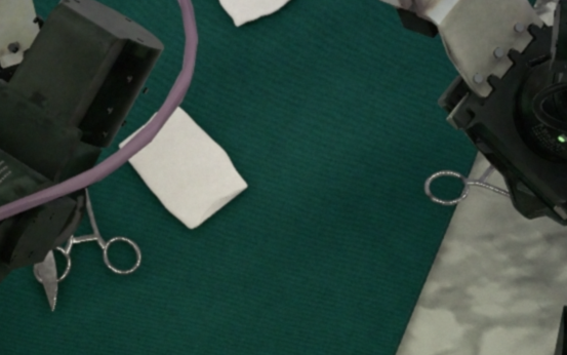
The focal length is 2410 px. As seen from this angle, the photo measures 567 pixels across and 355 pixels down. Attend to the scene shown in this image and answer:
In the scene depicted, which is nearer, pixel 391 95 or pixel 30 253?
pixel 30 253

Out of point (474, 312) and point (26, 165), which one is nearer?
point (26, 165)

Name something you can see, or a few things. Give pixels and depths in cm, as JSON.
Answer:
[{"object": "silver hemostat", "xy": [92, 221], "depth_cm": 147.1}, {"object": "silver clamp", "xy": [483, 185], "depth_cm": 142.1}, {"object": "silver scissors", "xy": [47, 273], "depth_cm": 145.3}]

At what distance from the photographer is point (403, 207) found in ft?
4.867

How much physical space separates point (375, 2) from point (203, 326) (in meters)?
0.244

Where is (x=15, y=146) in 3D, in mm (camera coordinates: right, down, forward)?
(-132, -15, 1191)

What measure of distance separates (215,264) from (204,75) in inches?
5.01

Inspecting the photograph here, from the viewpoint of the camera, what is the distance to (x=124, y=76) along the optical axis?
1.203 metres

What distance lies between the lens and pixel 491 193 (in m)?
1.491

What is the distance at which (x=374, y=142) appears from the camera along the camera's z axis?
1501 millimetres

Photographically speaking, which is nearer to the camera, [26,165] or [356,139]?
[26,165]

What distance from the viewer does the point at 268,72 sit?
4.980 ft

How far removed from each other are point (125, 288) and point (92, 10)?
0.291 meters

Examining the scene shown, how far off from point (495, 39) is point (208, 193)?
0.811ft

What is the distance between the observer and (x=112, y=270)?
4.791 feet

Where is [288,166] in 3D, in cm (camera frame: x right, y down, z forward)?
(0.3, -0.7, 149.3)

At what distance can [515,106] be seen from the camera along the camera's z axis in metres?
1.306

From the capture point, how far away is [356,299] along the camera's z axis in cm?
146.0
